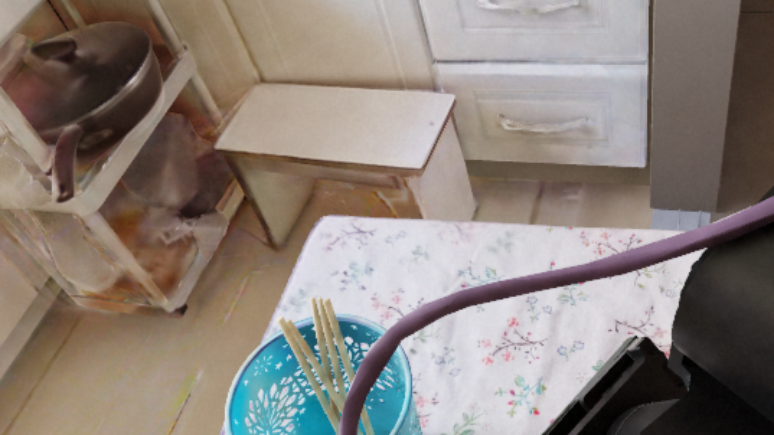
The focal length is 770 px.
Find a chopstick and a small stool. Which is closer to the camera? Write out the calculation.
Chopstick: at (326, 405), depth ≈ 57.0 cm
Small stool: at (326, 120), depth ≈ 121.5 cm
Comparison: 57.0 < 121.5
Answer: chopstick
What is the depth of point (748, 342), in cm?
21.3
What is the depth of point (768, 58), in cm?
147.1
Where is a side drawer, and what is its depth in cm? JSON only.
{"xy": [541, 13], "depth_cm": 106.4}
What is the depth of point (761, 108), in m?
1.39
